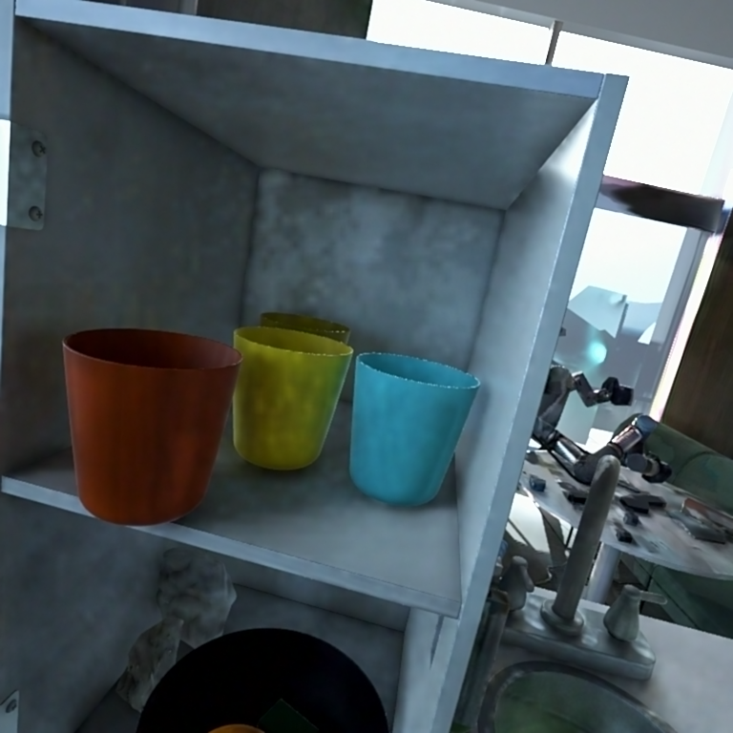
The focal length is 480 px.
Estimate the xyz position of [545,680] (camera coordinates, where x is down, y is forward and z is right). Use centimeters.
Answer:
(25.9, 39.5, 14.7)

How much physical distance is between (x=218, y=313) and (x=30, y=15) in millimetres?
263

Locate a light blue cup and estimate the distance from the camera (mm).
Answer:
[407, 413], 267 mm

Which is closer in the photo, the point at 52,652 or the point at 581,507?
the point at 52,652

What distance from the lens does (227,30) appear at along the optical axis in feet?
0.62

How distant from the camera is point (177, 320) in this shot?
37.7 cm

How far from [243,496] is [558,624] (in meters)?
0.32

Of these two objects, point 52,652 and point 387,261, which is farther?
point 387,261

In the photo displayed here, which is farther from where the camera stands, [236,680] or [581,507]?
[581,507]

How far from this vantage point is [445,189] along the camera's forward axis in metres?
0.40

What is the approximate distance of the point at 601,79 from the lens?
0.17 meters

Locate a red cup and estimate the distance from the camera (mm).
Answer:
[121, 429], 200 mm

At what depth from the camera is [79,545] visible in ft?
1.05

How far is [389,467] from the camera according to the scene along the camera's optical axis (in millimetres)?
279

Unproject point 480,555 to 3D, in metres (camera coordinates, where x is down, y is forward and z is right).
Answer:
(0.082, 0.208, 0.050)

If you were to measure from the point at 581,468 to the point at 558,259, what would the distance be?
61.18 inches

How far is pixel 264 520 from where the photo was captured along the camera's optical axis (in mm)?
251

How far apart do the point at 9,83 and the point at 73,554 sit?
0.27 m

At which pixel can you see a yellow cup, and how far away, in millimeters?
(292,378), 283 millimeters

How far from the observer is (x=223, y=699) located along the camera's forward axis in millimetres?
390
